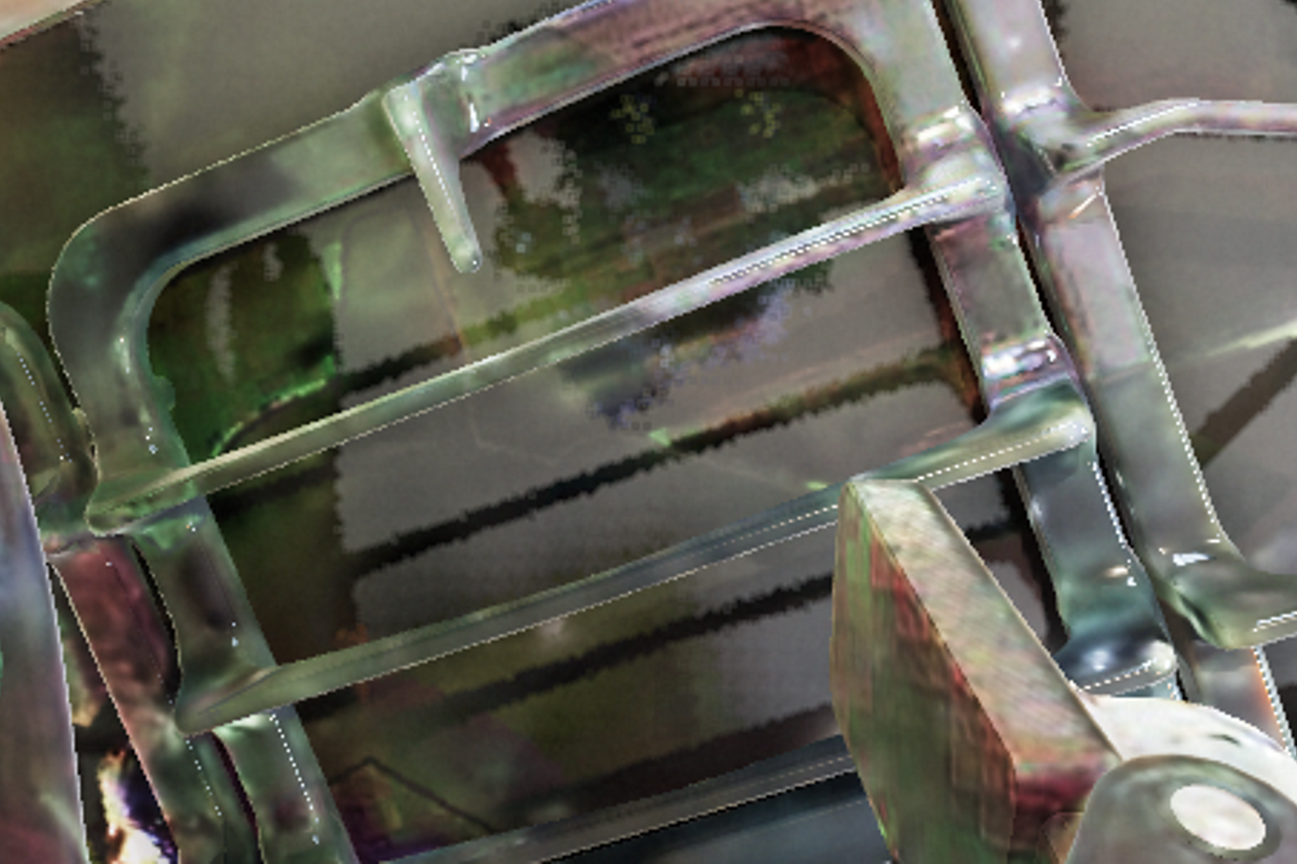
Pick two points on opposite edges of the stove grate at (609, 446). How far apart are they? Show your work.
Physical span ≈ 20.8 cm
Endpoints: (166, 607), (1035, 292)
Span in pixels = √((1035 - 166)² + (607 - 292)²) = 924 px
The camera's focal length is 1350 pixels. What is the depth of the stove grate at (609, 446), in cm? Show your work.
Distance from the camera = focal length · physical span / span in pixels = 1350 · 20.8 / 924 = 30.4 cm
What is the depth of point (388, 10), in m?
0.321
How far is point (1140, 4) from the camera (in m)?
0.297
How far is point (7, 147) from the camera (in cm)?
34.0
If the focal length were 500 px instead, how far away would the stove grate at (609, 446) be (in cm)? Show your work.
Distance from the camera = focal length · physical span / span in pixels = 500 · 20.8 / 924 = 11.3 cm
